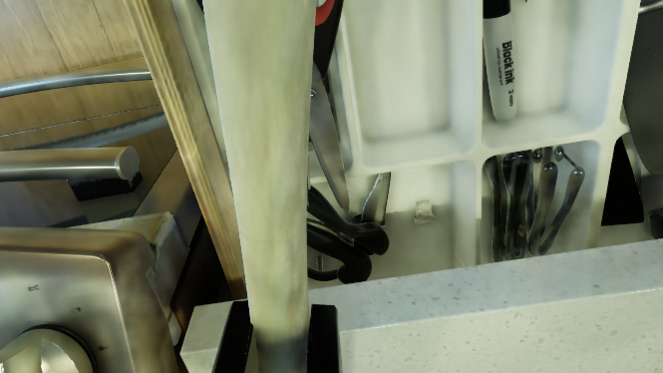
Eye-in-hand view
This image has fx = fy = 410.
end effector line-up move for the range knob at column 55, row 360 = 12 centimetres to the left, then 9 centimetres down.
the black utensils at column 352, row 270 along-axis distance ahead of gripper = 22 centimetres.
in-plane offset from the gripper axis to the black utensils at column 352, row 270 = 4 centimetres to the right, then 13 centimetres down.
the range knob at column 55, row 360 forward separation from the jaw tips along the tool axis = 8 centimetres.
